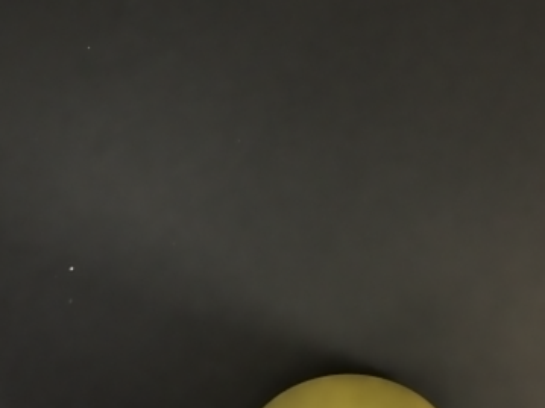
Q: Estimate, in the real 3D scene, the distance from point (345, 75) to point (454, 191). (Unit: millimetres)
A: Roughly 58 mm.
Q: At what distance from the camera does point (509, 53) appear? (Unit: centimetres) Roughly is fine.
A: Roughly 18 cm.
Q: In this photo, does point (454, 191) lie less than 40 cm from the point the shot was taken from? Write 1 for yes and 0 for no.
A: 1
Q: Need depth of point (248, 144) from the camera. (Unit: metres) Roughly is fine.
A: Roughly 0.19 m.
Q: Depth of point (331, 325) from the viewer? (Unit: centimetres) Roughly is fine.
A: Roughly 19 cm.
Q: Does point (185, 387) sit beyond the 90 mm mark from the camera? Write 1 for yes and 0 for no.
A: 1
